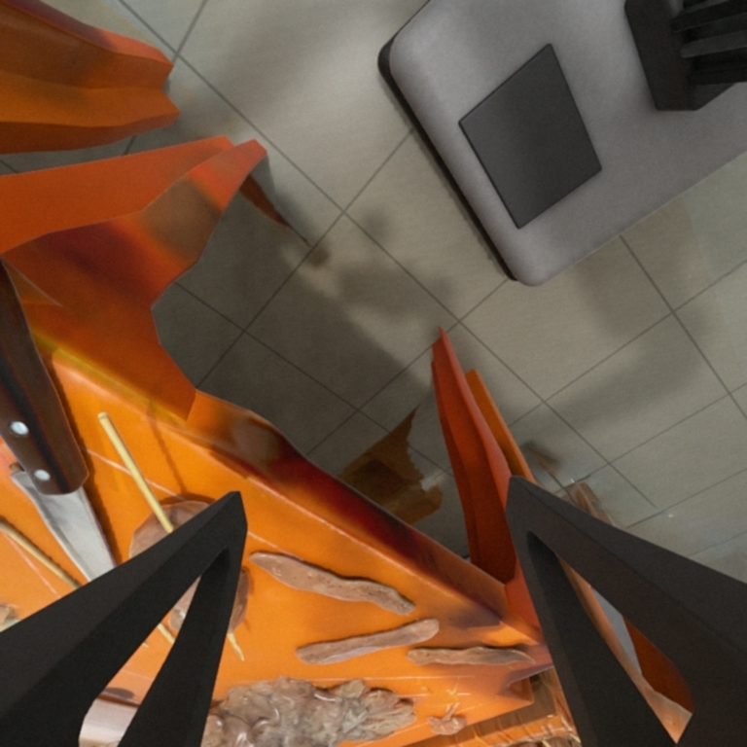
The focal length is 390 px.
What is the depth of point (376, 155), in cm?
77.3
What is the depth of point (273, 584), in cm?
28.8
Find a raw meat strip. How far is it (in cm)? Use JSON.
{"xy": [489, 653], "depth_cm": 35.3}
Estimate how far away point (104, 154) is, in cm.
75.8
